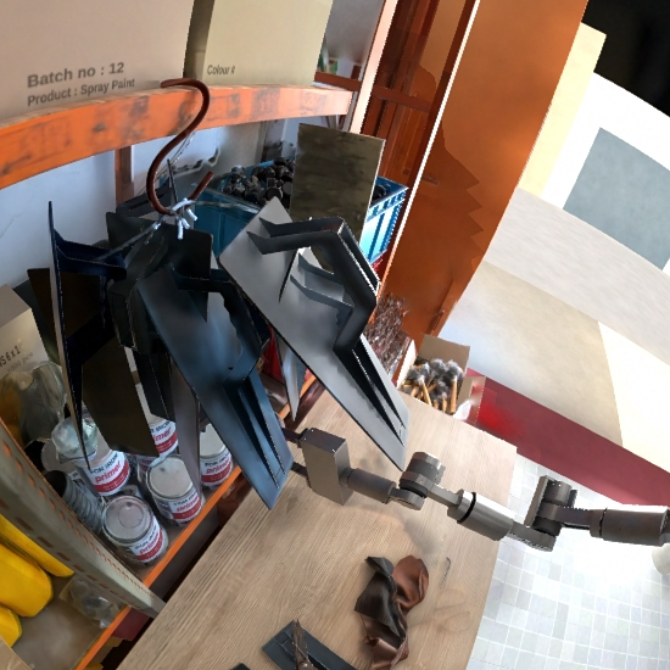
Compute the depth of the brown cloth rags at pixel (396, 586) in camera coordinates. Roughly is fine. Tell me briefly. It's roughly 67 cm from the lens.
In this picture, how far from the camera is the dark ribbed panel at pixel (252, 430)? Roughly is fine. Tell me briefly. 40 cm from the camera.
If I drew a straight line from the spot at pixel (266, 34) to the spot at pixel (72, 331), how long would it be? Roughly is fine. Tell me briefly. The distance is about 40 cm.
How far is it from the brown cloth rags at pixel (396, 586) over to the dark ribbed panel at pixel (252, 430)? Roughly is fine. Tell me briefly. approx 54 cm
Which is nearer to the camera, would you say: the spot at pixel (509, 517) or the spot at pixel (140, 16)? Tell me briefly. Going with the spot at pixel (140, 16).
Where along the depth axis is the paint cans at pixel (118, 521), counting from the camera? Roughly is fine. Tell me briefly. Around 55 cm.
